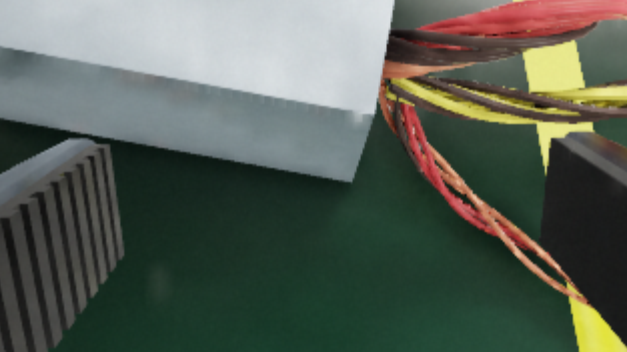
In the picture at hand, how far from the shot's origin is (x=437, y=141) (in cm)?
22.2

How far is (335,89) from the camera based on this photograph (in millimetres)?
136

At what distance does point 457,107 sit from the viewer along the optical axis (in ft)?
0.54

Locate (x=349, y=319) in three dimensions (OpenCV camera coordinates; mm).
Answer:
(14, 52, 209)

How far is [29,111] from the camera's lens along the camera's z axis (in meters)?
0.20

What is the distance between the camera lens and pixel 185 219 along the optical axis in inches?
8.55

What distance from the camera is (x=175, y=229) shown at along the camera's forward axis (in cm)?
21.6

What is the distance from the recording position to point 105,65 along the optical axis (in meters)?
0.14

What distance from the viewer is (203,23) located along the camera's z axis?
139mm

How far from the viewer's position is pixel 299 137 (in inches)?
6.57
